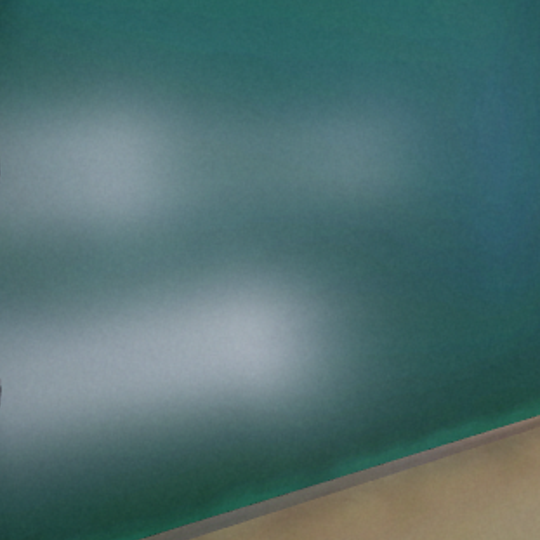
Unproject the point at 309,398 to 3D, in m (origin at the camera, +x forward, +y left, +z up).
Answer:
(0.349, -0.011, -0.037)

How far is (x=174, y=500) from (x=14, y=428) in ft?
0.17

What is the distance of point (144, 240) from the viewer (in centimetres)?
31.1

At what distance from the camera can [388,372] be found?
0.37 m

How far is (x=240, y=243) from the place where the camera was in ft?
1.09

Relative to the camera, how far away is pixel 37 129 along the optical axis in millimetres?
292

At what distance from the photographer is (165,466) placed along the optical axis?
315 millimetres

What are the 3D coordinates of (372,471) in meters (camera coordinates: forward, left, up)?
(0.365, -0.031, -0.061)

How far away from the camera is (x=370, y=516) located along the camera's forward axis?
39.0 cm

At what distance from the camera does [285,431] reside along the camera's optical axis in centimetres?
34.2

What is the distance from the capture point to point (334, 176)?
0.35 meters

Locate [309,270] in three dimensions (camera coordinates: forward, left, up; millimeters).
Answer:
(349, -11, 0)

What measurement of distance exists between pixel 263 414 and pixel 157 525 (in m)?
0.04

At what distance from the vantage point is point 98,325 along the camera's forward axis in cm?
30.2
